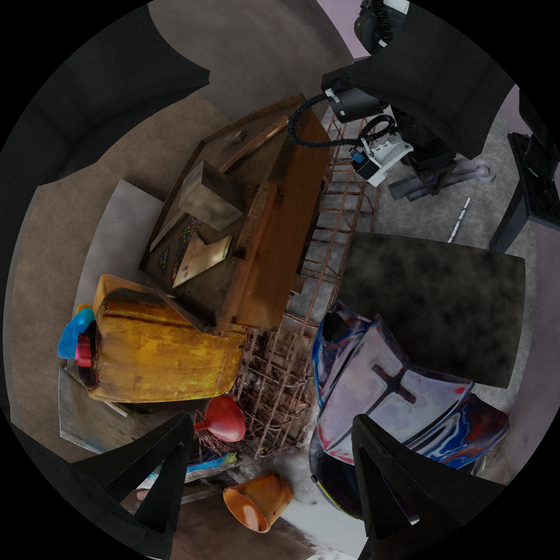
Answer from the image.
What's the z-distance of the rectangular block at 214,194 from the camera? -> 252 mm.
What's the z-distance of the rusty rebar grid at 340,213 from the camera? -> 484 mm.
What's the z-distance of the spot at pixel 133,299 from the camera? -> 327 mm.
What's the z-distance of the spot at pixel 299,264 from the camera? -> 481 mm.
What's the z-distance of the orange bucket at 244,504 from the camera? -> 464 mm.
What's the z-distance of the spot at pixel 315,108 from the camera? -> 922 mm.
How far into the scene is the spot at pixel 80,349, counting from the camera? -> 216 mm.
Is the separation between the spot at pixel 385,103 and the camera under 480 mm? -> Yes.
